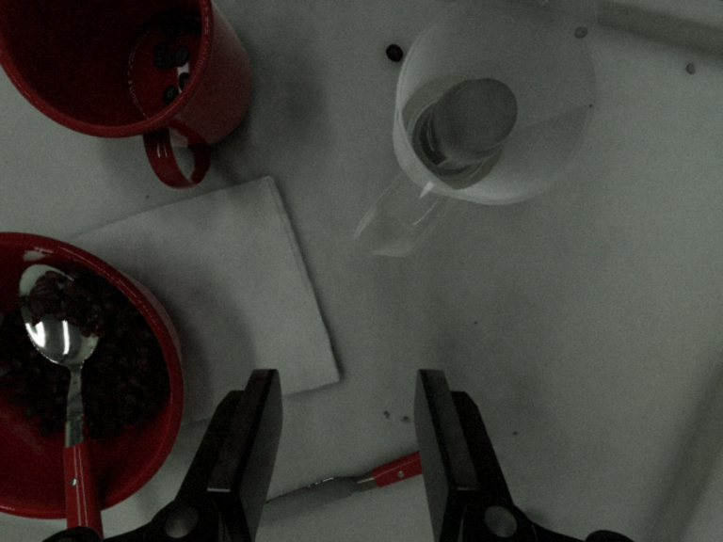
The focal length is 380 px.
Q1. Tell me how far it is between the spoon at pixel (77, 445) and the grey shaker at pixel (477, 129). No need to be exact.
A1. Around 27 cm.

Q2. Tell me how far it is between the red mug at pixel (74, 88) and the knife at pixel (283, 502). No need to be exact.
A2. Around 29 cm.

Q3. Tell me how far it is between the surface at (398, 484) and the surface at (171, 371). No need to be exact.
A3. Around 18 cm.

